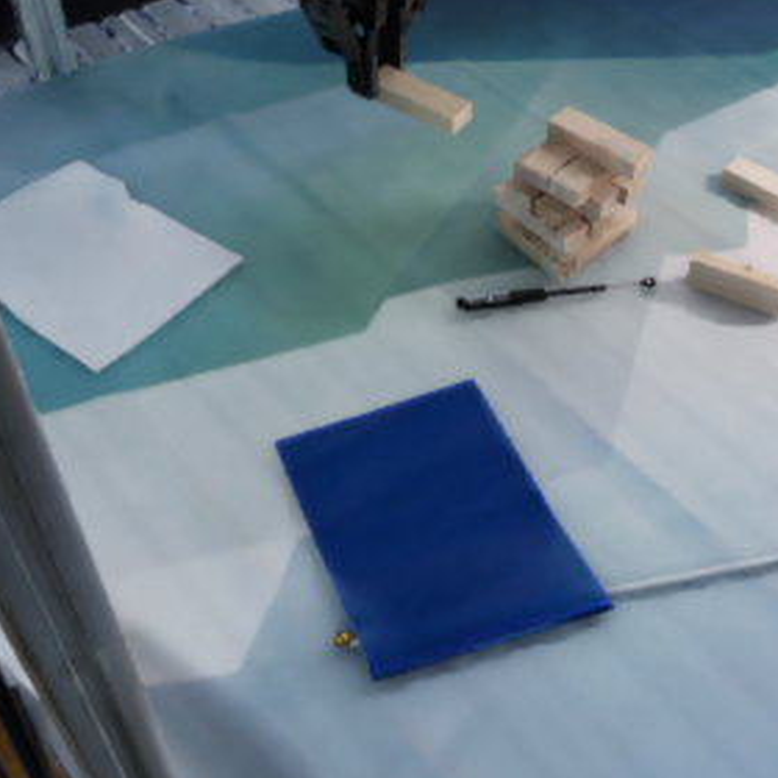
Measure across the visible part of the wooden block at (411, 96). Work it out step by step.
Physical span ~ 7.1 cm
Endpoints: (378, 81), (468, 122)
Span in pixels = sqrt((468 - 378)**2 + (122 - 81)**2) = 99 px
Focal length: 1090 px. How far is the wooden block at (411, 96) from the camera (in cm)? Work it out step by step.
Distance = focal length * physical span / span in pixels = 1090 * 7.1 / 99 = 78.2 cm
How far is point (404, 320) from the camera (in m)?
0.777
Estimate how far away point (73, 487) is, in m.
0.659
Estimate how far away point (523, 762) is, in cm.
56.9
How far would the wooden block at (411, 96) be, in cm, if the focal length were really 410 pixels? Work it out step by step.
Distance = focal length * physical span / span in pixels = 410 * 7.1 / 99 = 29.4 cm
